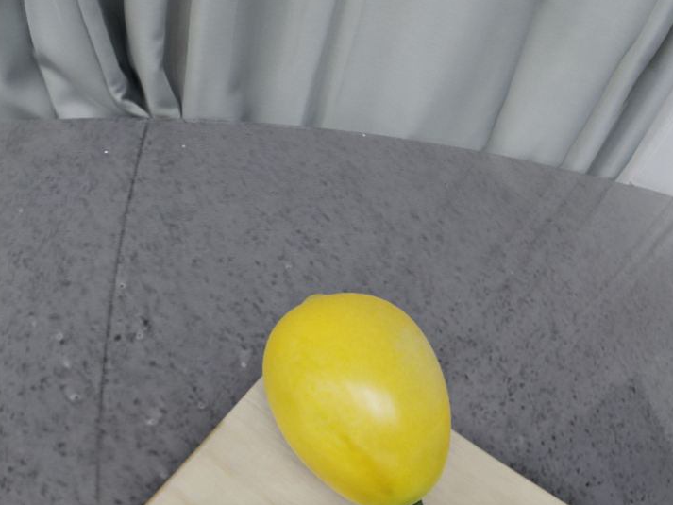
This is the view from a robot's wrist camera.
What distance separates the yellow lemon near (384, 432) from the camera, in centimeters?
It's 13.2cm away.
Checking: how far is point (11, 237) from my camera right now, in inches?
Looks like 9.3in.
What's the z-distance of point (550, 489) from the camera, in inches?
It's about 8.0in away.
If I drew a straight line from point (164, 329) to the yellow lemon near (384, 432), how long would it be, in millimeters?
I get 137mm.
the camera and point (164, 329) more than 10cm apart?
yes
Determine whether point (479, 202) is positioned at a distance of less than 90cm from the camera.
yes
